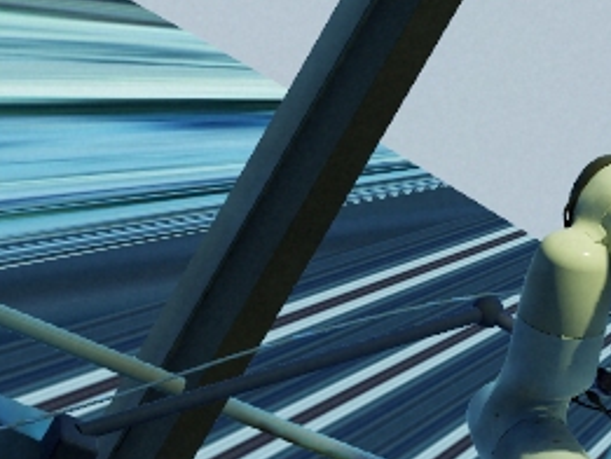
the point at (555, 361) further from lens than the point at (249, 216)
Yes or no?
No
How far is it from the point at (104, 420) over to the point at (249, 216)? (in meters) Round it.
0.8
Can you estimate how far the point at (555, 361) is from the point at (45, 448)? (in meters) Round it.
0.7
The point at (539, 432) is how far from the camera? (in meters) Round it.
2.4
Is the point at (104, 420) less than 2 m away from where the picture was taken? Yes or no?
No
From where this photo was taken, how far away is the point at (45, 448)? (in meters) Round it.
2.6
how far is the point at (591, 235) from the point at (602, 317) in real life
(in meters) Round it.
0.1
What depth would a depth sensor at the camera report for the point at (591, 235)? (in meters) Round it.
2.3
